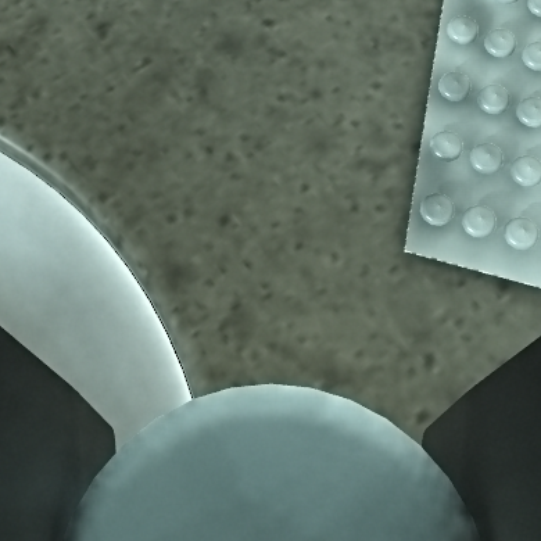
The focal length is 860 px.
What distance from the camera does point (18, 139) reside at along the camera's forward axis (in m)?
0.255

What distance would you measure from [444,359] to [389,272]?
28 millimetres

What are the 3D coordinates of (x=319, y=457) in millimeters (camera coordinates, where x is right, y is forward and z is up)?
(3, 59, -13)

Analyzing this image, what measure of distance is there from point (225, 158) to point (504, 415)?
0.672 feet

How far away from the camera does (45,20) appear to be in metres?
0.266

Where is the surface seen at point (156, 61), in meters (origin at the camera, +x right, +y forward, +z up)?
(-0.036, 0.262, 0.065)

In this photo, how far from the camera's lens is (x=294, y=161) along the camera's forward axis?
0.829 feet

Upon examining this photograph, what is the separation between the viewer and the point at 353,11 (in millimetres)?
269

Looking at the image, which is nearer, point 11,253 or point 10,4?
point 10,4

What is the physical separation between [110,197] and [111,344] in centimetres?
8.1

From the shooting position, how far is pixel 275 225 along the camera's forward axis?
9.71 inches

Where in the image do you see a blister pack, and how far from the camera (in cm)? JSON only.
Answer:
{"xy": [513, 207], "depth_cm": 24.6}

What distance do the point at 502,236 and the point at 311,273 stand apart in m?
0.055

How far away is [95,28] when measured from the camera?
0.266 meters

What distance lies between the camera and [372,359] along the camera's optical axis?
0.235 meters

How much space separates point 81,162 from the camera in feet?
0.826

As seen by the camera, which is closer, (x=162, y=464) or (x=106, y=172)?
(x=162, y=464)

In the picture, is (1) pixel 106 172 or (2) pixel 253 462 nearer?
(2) pixel 253 462
